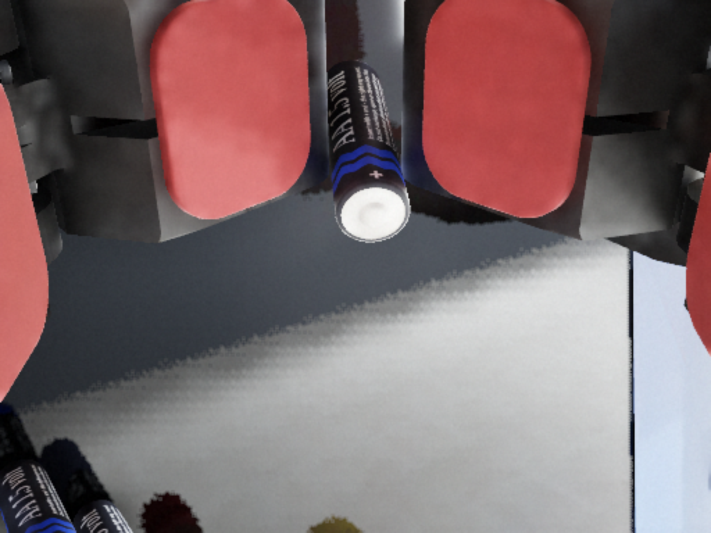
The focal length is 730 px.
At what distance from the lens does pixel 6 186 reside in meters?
0.081

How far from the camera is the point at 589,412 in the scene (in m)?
0.343

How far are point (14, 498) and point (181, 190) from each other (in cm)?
11.6

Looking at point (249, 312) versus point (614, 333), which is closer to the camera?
point (249, 312)

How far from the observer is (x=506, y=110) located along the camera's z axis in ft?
0.380

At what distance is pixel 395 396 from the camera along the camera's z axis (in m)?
0.275

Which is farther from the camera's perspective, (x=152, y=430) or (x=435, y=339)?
(x=435, y=339)

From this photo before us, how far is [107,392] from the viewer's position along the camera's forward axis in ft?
0.702

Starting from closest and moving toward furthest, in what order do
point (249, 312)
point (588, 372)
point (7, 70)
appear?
point (7, 70)
point (249, 312)
point (588, 372)

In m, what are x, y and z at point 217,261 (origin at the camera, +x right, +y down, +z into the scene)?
(-0.043, -0.002, 0.226)

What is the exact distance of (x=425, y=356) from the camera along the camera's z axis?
280 millimetres

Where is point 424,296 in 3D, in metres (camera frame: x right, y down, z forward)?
(0.026, 0.011, 0.274)

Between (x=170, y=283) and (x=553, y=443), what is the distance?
0.654 feet

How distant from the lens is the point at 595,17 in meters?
0.103

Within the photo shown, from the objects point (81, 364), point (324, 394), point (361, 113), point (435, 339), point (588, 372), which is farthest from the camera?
point (588, 372)

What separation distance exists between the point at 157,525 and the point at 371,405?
0.084 metres

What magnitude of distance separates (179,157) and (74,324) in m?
0.112

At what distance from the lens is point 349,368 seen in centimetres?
26.1

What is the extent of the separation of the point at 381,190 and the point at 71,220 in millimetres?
52

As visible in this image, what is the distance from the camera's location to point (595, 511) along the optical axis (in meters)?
0.360

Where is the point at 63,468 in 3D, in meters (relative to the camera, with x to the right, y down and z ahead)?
(-0.084, 0.058, 0.211)

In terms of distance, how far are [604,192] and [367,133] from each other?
0.155 ft

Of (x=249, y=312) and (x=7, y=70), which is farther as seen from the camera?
(x=249, y=312)
